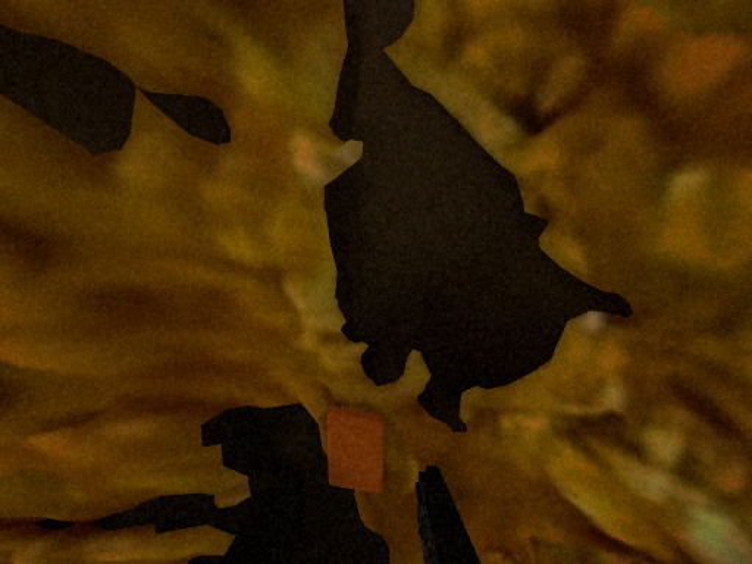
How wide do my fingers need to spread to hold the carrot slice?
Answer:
1.9 cm
